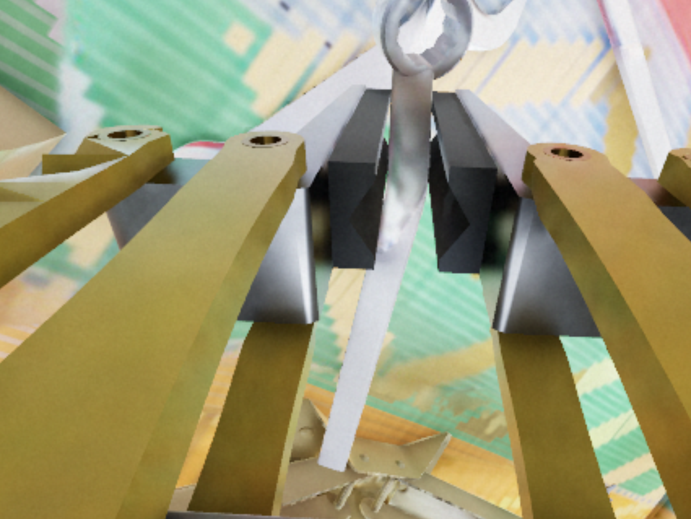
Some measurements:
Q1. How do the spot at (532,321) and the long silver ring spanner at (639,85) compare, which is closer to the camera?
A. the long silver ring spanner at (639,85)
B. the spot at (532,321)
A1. B

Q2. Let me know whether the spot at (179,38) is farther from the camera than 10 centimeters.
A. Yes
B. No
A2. A

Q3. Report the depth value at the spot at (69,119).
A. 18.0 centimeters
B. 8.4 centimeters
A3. A

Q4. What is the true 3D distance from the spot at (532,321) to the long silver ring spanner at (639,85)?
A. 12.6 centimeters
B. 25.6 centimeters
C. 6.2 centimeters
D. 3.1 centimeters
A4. B

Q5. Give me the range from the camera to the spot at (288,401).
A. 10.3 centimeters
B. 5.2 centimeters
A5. B

